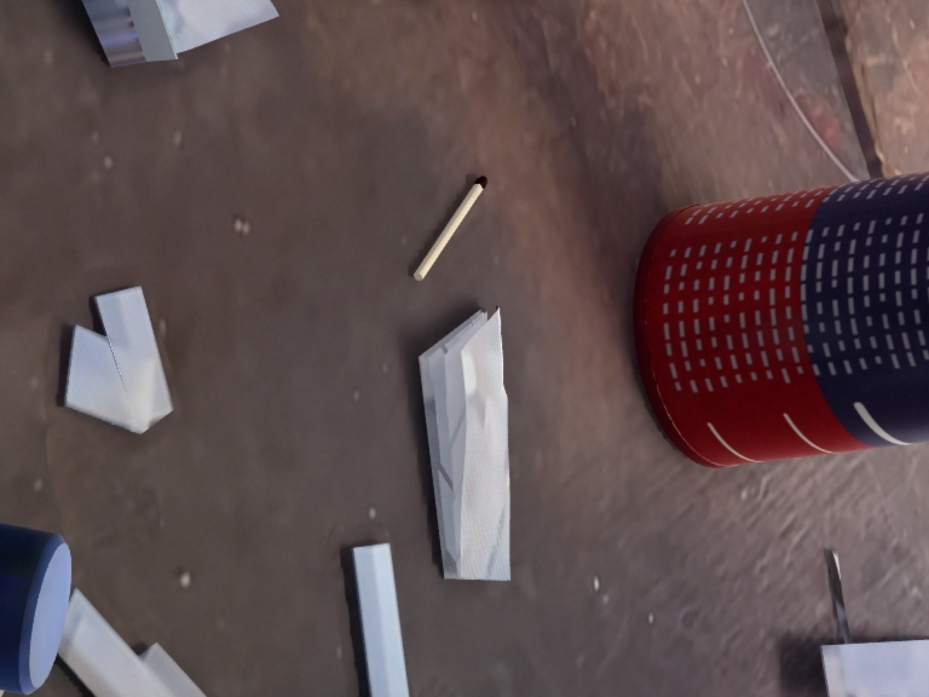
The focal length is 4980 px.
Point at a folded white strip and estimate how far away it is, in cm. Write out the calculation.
Pixel: (474, 418)
Opposite edges: (458, 326), (481, 579)
Apparent span = sqrt((481 - 458)**2 + (579 - 326)**2) = 254 px
True span ~ 5.8 cm
Distance from the camera = focal length * true span / apparent span = 4980 * 5.8 / 254 = 113.7 cm
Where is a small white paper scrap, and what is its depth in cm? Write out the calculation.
Pixel: (119, 317)
Opposite edges: (117, 291), (153, 424)
Apparent span = sqrt((153 - 117)**2 + (424 - 291)**2) = 138 px
True span ~ 2.9 cm
Distance from the camera = focal length * true span / apparent span = 4980 * 2.9 / 138 = 104.7 cm
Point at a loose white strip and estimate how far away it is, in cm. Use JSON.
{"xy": [373, 569], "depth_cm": 109.2}
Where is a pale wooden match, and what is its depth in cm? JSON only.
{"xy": [432, 254], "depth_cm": 112.4}
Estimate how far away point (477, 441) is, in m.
1.12
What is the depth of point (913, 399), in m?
1.16
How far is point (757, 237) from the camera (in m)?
1.18
